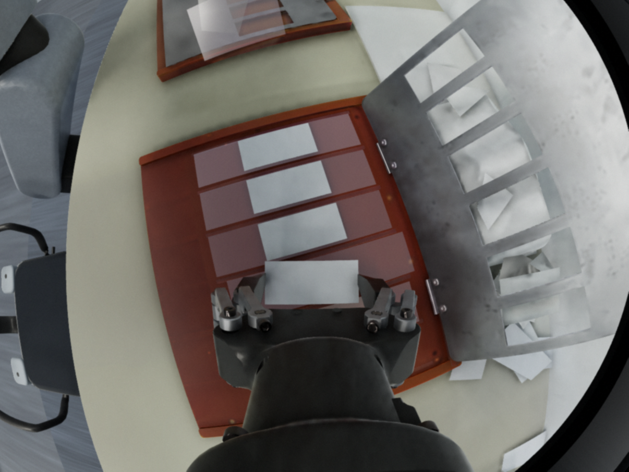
The distance from the fingertips to the translucent film at 228,202 is 4.3 inches.
The axial distance from the jaws to the translucent film sheet at 217,36 is 4.7 inches.
The vertical component of the translucent film sheet at 217,36's offset from the gripper axis, in the wrist image, is 11.1 inches up.
Measured left/right from the fingertips, the translucent film sheet at 217,36 sits 4.8 inches to the left.
